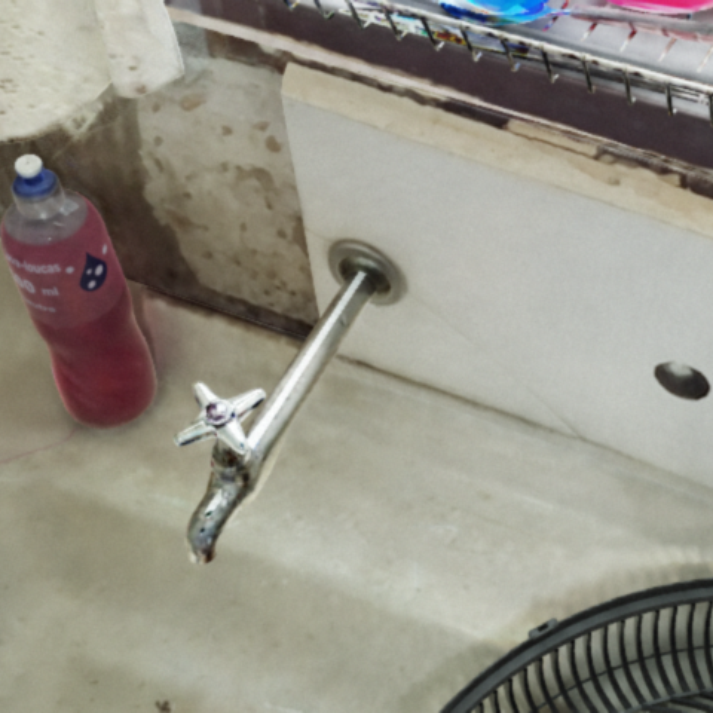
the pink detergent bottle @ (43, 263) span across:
6.4 centimeters
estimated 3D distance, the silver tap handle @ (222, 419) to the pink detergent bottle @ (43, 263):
21.8 centimeters
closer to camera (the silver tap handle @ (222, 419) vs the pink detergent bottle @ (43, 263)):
The silver tap handle
